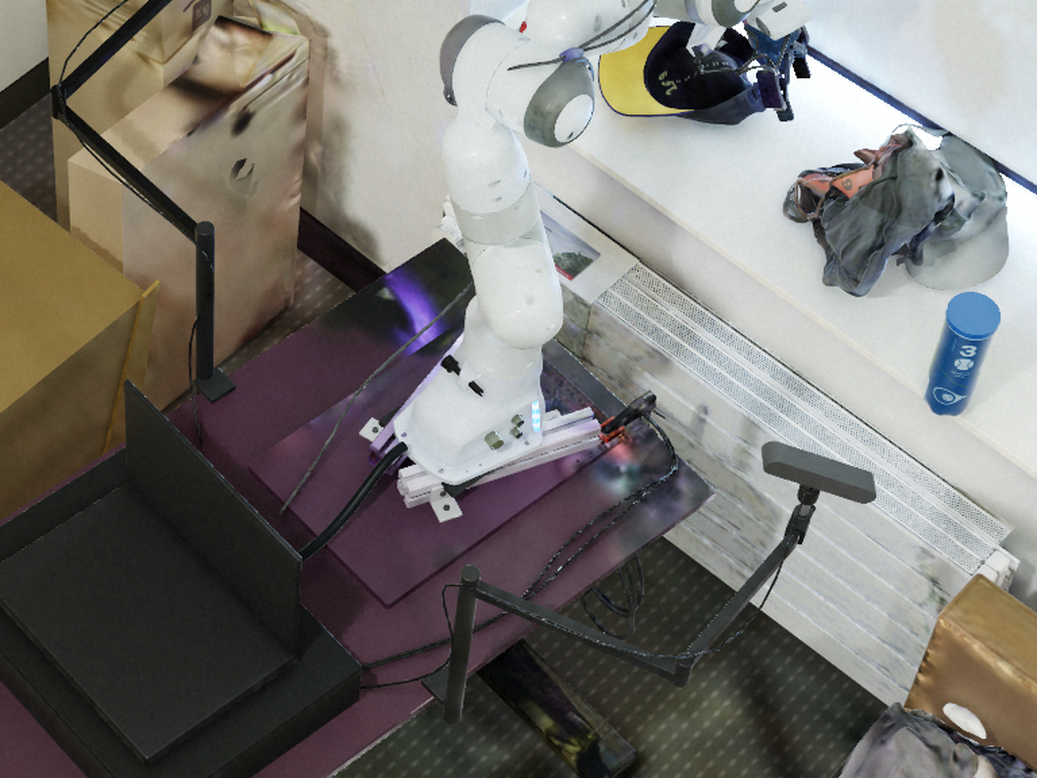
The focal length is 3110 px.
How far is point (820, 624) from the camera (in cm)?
496.6
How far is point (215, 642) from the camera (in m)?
4.129
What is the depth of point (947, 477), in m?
4.723
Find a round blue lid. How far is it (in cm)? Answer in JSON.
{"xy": [968, 315], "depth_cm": 441.8}
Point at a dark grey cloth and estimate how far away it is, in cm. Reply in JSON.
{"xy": [866, 197], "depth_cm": 451.0}
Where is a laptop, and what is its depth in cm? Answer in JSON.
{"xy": [178, 643], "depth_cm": 412.1}
